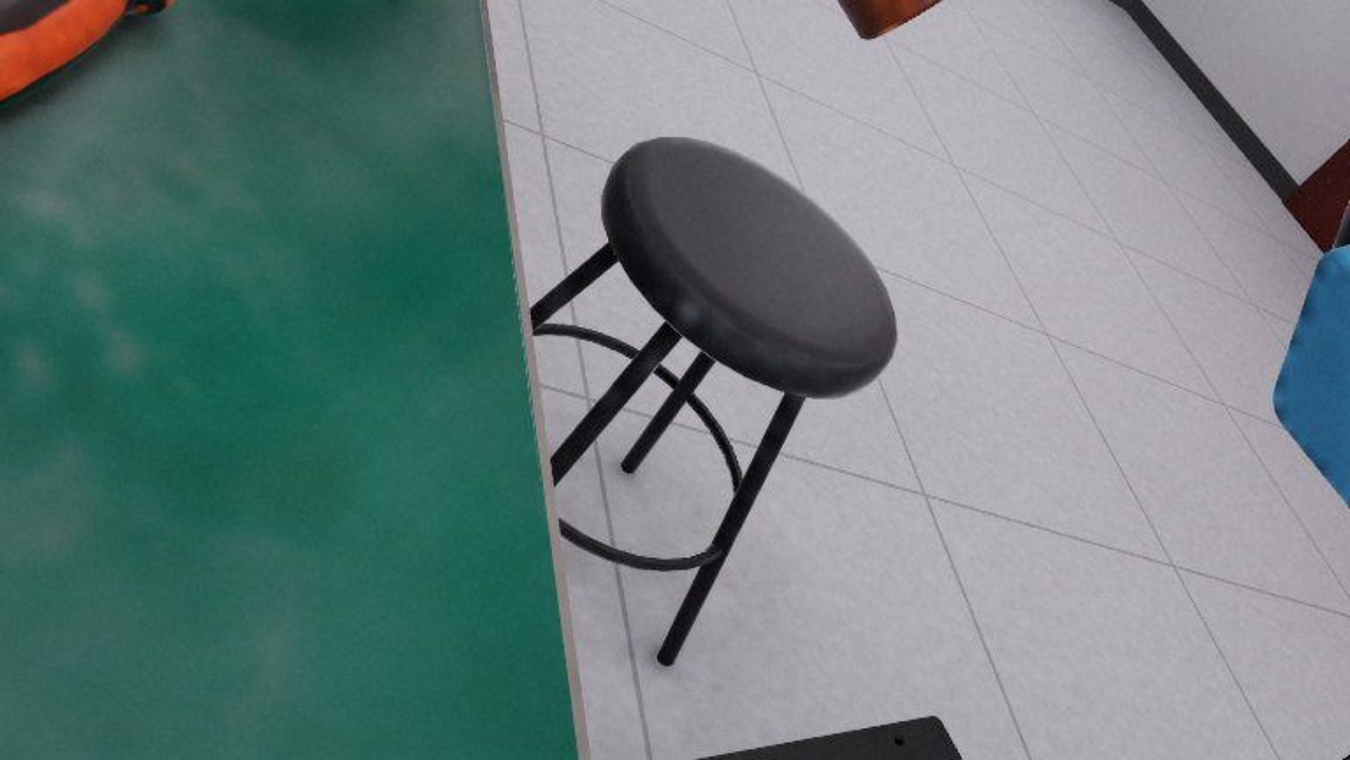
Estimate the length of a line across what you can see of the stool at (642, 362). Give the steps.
Physical size ≈ 29.3 cm
Endpoints: (546, 293), (775, 458)
Apparent size = √((775 − 546)² + (458 − 293)²) = 282 px
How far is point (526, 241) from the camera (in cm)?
180.2
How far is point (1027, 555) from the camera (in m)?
1.964
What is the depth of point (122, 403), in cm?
27.4
